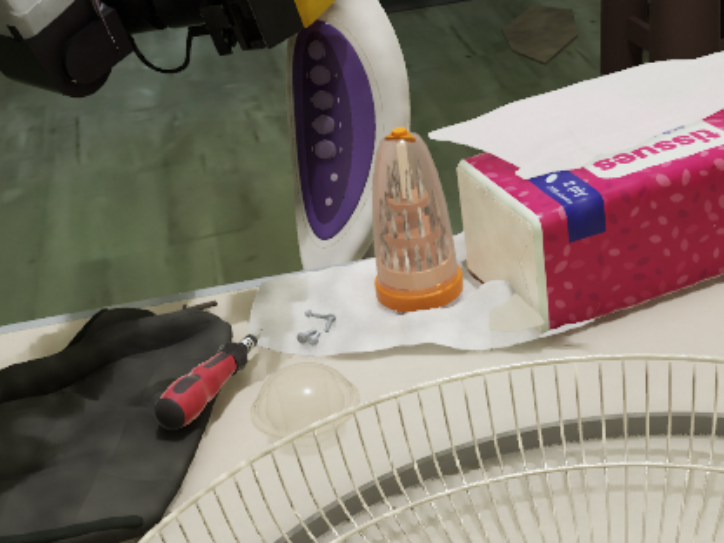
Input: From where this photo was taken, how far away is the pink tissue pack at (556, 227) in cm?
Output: 73.2
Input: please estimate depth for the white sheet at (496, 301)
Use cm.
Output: 77.5
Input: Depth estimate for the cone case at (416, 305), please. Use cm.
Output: 80.5
